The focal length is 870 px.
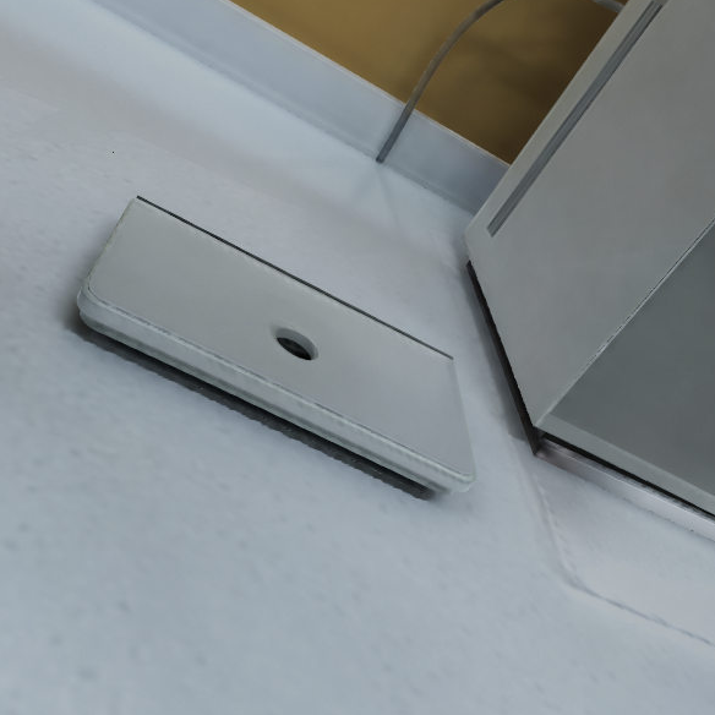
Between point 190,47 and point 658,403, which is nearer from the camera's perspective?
point 658,403

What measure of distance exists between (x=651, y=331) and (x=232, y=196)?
253 millimetres

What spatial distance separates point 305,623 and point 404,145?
0.540 metres

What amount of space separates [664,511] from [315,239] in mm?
258

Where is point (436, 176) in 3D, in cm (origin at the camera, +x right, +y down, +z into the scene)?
(7.0, -16.0, 77.0)

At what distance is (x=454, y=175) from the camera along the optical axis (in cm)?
77.0

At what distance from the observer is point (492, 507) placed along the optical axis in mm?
413

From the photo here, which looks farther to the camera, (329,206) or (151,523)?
(329,206)

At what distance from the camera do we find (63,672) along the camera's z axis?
22.9 centimetres

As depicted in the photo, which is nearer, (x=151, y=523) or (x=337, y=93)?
(x=151, y=523)

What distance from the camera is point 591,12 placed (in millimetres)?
715

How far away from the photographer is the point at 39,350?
0.320 metres

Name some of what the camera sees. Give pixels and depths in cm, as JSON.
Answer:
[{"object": "white rectangular slab", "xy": [419, 430], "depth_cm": 37.5}]

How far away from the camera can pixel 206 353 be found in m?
0.334

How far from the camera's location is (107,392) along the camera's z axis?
323mm

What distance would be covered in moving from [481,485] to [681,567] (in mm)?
130

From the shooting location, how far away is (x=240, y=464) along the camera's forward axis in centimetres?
33.5

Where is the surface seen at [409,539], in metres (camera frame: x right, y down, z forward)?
(0.021, 0.073, 0.358)
